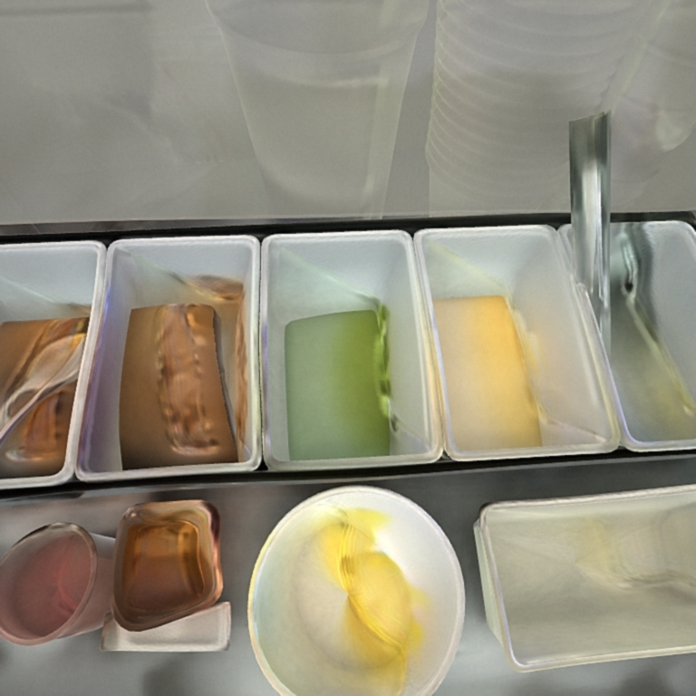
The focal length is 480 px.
estimated 3D distance, the translucent plastic box at (626, 583) to the point at (299, 586) (cm) = 20
closer: the translucent plastic box at (626, 583) or the point at (271, 598) = point at (271, 598)
the point at (299, 586) distance from viewpoint (cm) = 29
the point at (257, 437)–the point at (271, 598) distance (cm) = 9
distance camera to the point at (456, 666) (cm) = 28
spatial distance the point at (456, 666) to the point at (108, 264) (cm) = 31
the point at (257, 437) depth (cm) = 24
